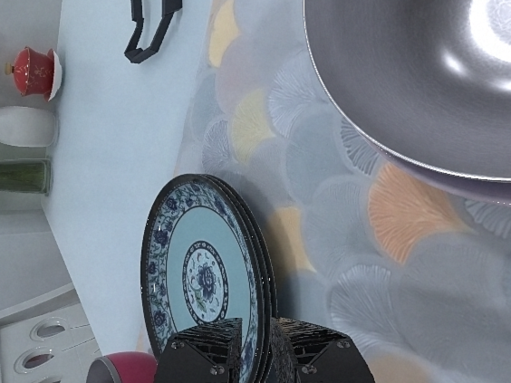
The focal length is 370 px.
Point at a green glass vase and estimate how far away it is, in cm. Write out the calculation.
Position in the image: (40, 170)
Edge pixels: (3, 160), (3, 191)
Span in pixels = 191 − 160 = 31 px
Actual span ≈ 6.8 cm
Depth = focal length × actual span / span in pixels = 370 × 6.8 / 31 = 81.2 cm
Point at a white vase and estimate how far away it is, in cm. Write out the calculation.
Position in the image: (24, 128)
Edge pixels: (12, 106), (12, 145)
Span in pixels = 145 − 106 = 39 px
Actual span ≈ 8.6 cm
Depth = focal length × actual span / span in pixels = 370 × 8.6 / 39 = 81.6 cm
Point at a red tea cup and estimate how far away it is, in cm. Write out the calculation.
Position in the image: (37, 72)
Edge pixels: (36, 93), (39, 52)
Span in pixels = √((39 − 36)² + (93 − 52)²) = 41 px
Actual span ≈ 8.7 cm
Depth = focal length × actual span / span in pixels = 370 × 8.7 / 41 = 78.5 cm
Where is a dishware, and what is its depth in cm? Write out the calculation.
Position in the image: (47, 95)
Edge pixels: (51, 98), (55, 53)
Span in pixels = √((55 − 51)² + (98 − 53)²) = 45 px
Actual span ≈ 9.7 cm
Depth = focal length × actual span / span in pixels = 370 × 9.7 / 45 = 79.8 cm
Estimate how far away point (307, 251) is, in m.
0.237
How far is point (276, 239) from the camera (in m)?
0.260
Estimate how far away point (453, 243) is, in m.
0.169
